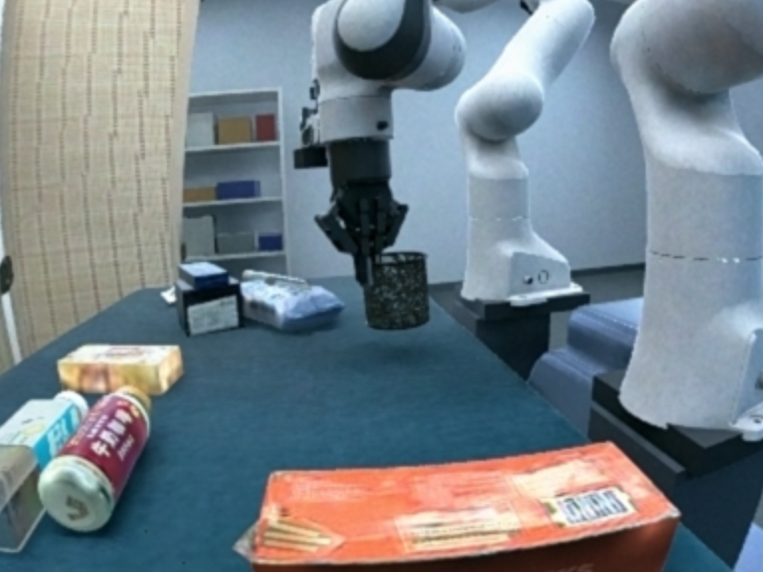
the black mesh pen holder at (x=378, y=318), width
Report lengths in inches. 3.1 inches
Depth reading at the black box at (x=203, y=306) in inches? 29.5 inches
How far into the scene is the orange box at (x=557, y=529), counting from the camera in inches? 8.2 inches
